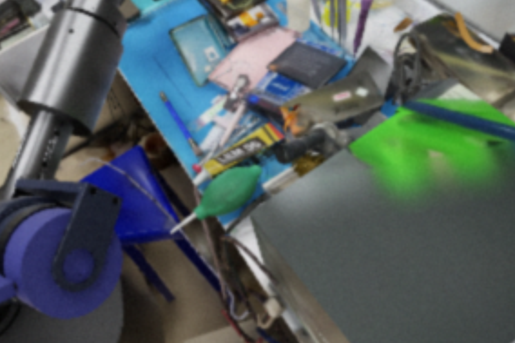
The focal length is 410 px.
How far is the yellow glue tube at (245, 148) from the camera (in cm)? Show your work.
True size: about 12.5 cm
Opposite edges: (206, 174), (277, 129)
Size in pixels = sqrt((277 - 206)^2 + (174 - 129)^2) = 84 px
Distance = focal length * true size / size in pixels = 410 * 12.5 / 84 = 61.0 cm
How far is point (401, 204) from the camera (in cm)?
33.4
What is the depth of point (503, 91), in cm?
49.5
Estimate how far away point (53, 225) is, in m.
0.268
